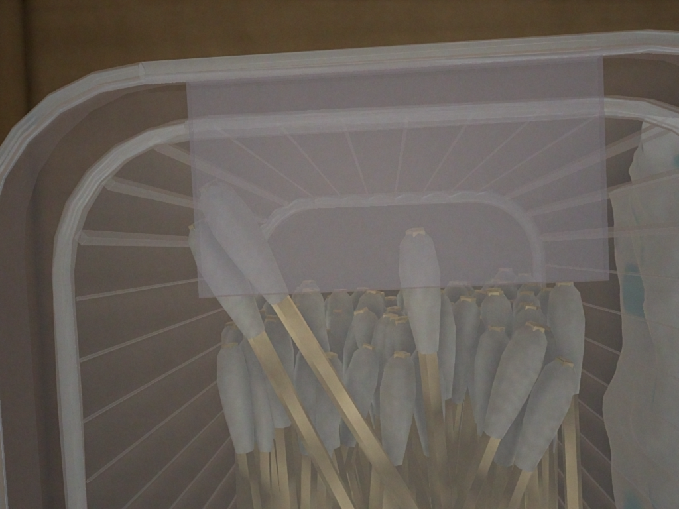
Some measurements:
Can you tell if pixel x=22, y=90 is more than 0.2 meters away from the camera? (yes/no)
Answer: No
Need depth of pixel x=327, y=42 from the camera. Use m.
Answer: 0.16 meters
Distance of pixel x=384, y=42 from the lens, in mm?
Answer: 157 millimeters
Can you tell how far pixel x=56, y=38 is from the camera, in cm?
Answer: 16 centimeters
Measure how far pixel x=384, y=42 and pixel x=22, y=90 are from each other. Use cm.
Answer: 8 centimeters
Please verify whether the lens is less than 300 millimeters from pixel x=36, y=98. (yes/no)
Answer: Yes
